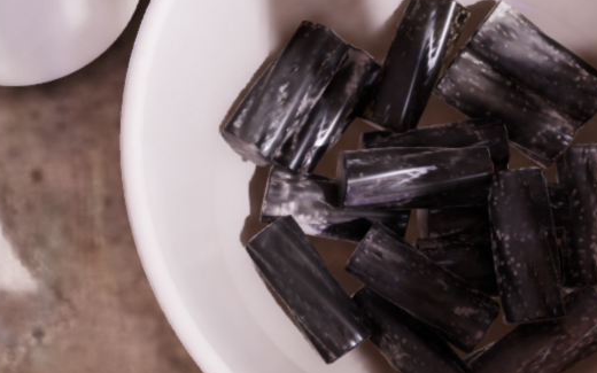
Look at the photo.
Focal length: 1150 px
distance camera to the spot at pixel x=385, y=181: 290 millimeters
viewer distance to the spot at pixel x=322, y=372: 291 millimeters
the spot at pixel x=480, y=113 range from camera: 311 millimeters
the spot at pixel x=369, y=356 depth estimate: 303 millimeters
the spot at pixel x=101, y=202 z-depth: 314 millimeters
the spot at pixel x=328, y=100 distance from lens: 304 millimeters
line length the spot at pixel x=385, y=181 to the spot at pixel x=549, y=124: 50 millimeters
